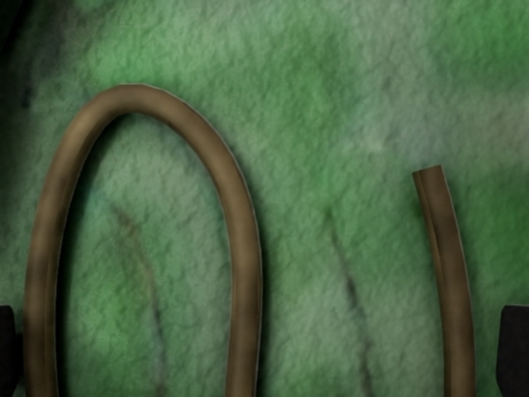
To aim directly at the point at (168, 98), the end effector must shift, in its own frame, up.
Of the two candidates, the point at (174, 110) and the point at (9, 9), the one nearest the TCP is the point at (174, 110).
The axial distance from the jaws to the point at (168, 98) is 7 mm.
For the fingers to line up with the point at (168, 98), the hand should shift 15 mm left.
